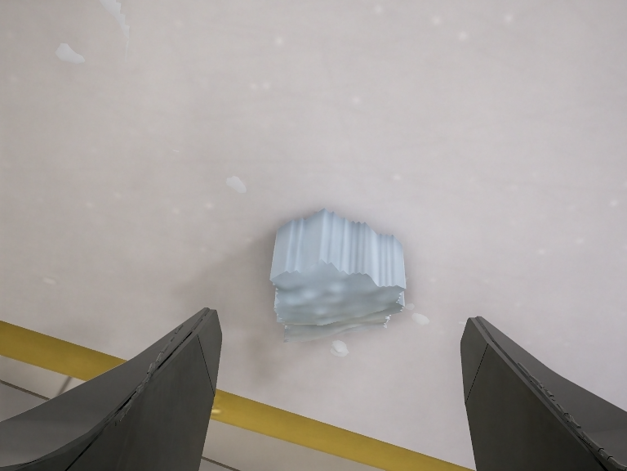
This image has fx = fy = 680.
What lateral offset separates the surface at column 43, row 250 from the gripper's fingertips?
7.5cm to the left
How distant is the surface at column 144, row 222 from the gripper fingertips?
~5.3cm
Which side of the fingers is the surface at column 103, row 118 on, and how far over?
5.2cm to the left
If we only count the gripper's forward direction, how far is the surface at column 103, row 118 from the fingertips?
~2.9cm
